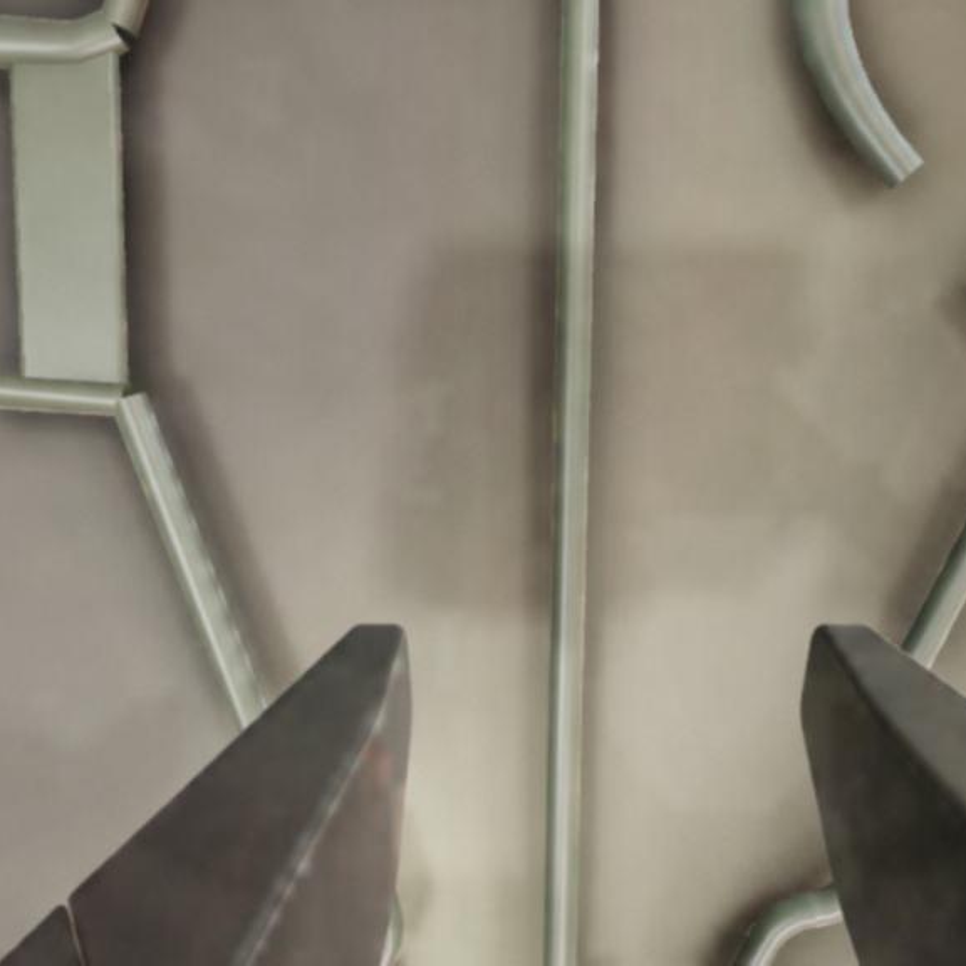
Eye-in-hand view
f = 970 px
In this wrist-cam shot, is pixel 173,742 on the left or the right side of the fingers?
Left
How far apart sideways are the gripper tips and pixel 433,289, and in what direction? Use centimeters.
Left by 2.5 centimeters
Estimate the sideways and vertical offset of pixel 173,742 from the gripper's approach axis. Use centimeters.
Left by 7.4 centimeters and down by 7.6 centimeters
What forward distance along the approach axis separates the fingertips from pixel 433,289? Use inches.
4.2 inches
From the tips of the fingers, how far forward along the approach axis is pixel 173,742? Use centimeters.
7.3 centimeters
